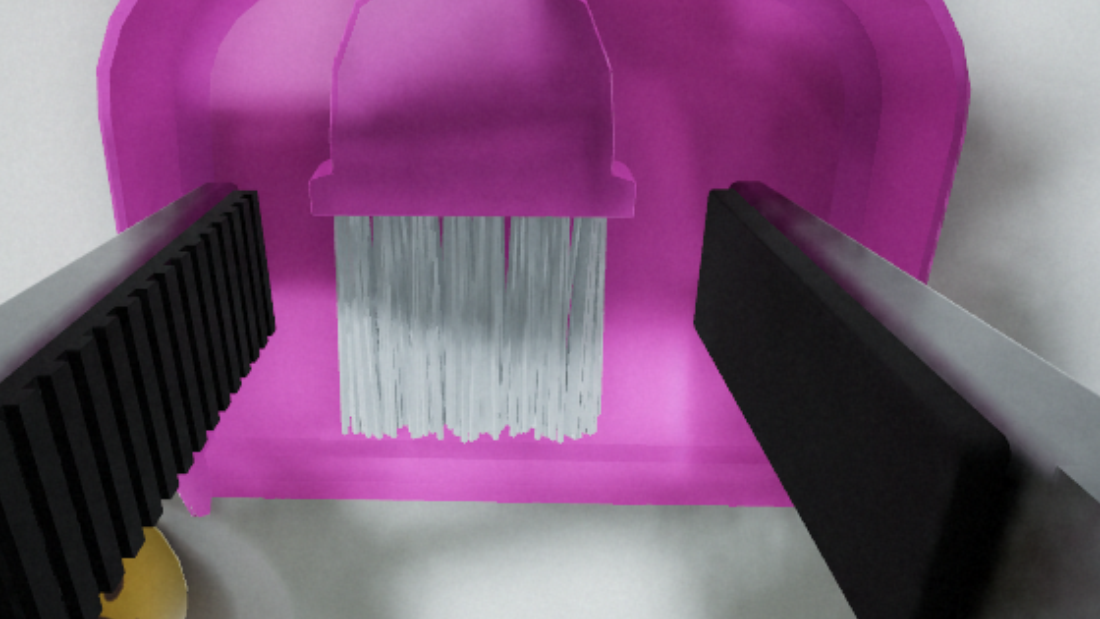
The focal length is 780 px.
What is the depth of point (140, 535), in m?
0.069
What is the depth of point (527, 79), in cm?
11.4
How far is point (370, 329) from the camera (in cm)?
13.7
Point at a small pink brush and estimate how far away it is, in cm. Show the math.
Position in the image: (419, 144)
Edges: (334, 219), (606, 219)
Size in pixels = 606 - 334 = 272 px
Actual size ~ 4.4 cm
Distance = focal length * actual size / size in pixels = 780 * 4.4 / 272 = 12.6 cm
